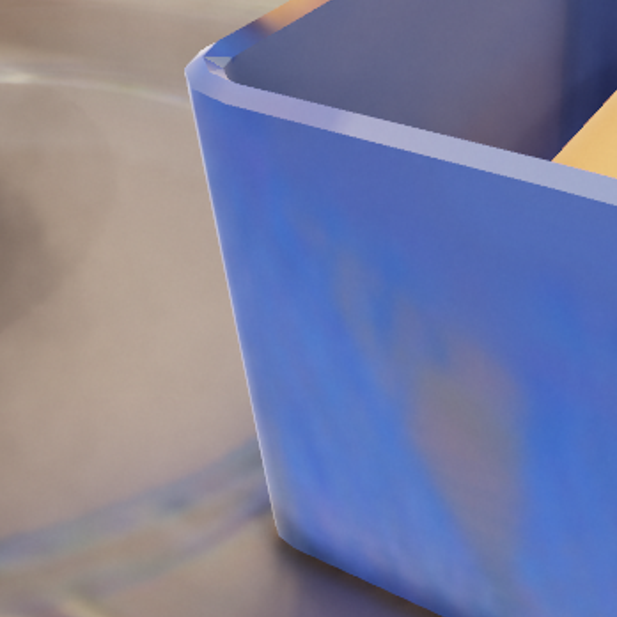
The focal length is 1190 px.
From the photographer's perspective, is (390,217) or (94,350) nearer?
(390,217)

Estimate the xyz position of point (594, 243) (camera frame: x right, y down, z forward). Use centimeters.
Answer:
(5.0, -1.1, 21.2)

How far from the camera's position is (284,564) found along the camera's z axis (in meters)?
0.321

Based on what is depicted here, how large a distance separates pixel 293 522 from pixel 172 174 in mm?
232

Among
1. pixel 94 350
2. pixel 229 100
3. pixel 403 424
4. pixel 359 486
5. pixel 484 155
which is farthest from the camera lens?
pixel 94 350

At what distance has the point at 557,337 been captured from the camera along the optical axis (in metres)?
0.229

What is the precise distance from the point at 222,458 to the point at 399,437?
100 mm

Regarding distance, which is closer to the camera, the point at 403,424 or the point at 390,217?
the point at 390,217

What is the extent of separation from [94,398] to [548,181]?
0.693 ft

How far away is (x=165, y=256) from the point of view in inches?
17.98

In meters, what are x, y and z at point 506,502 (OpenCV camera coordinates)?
(0.044, 0.043, 0.265)

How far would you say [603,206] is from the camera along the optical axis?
0.679 feet

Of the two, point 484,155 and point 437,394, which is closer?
point 484,155

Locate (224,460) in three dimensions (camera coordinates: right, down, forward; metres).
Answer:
(-0.026, 0.046, 0.358)

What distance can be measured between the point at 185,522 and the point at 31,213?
0.642ft

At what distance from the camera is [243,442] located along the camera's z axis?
0.365 meters

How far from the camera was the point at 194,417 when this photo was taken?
1.230 feet

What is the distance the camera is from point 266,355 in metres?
0.282

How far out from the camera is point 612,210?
0.206m

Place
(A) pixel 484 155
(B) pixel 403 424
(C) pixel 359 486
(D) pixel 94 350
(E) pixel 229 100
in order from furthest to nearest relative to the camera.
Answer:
(D) pixel 94 350, (C) pixel 359 486, (B) pixel 403 424, (E) pixel 229 100, (A) pixel 484 155

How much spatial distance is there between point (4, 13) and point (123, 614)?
457 millimetres

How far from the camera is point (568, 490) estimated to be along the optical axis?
9.89 inches

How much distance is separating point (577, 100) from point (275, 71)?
21.1 cm
